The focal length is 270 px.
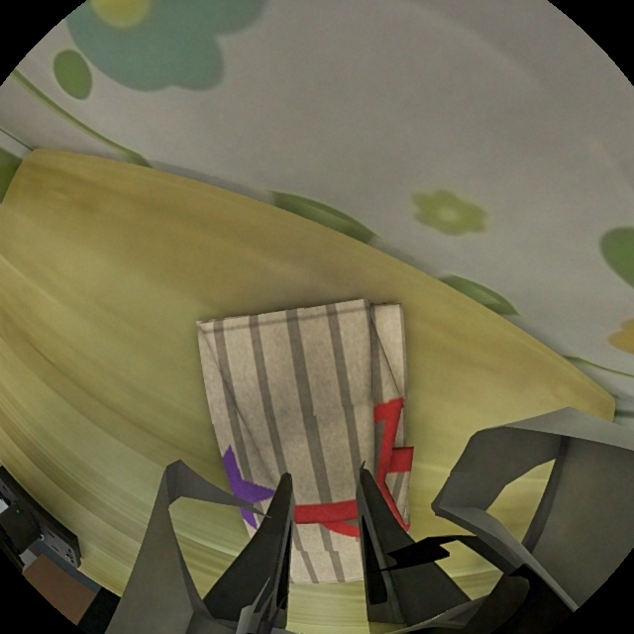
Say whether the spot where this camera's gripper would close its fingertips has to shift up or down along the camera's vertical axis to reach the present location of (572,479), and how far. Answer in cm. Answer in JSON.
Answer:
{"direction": "up", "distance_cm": 5.7}

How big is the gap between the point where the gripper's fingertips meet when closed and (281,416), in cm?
7.7

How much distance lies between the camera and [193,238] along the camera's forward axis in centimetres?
18.8

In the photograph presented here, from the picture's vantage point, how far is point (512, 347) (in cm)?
21.0

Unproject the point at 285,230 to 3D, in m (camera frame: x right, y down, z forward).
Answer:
(-0.023, -0.065, 0.194)

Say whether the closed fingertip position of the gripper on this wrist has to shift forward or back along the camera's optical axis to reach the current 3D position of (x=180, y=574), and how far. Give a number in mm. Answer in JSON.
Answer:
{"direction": "back", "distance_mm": 90}

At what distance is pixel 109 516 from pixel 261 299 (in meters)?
0.307

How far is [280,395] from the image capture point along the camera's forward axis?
17.4cm

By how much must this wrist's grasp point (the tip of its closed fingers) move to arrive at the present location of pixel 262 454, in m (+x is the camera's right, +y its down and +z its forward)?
(-0.043, 0.029, 0.072)

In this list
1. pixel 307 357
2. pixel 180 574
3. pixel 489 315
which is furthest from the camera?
pixel 489 315

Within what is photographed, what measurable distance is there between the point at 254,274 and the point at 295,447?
0.127 metres

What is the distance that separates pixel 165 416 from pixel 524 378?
33.5 cm

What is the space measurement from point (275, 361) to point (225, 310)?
2.17 inches

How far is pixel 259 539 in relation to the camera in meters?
0.062

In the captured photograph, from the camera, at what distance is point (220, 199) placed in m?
0.190

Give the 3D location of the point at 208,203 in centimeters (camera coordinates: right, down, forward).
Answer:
(-8.6, -9.0, 18.9)

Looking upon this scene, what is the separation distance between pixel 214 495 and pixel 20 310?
1.196ft

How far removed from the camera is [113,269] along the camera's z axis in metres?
0.183

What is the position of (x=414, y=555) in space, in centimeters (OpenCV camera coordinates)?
(0.6, 1.4, 1.1)

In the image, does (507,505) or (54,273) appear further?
(507,505)

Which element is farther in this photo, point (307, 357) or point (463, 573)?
point (463, 573)

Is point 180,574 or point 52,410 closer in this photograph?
point 180,574

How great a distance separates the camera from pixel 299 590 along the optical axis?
0.196m

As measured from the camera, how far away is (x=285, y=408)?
0.572 ft

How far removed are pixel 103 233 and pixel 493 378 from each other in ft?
1.247

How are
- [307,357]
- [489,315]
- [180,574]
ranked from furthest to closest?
[489,315]
[307,357]
[180,574]

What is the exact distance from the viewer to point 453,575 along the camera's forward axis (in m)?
0.211
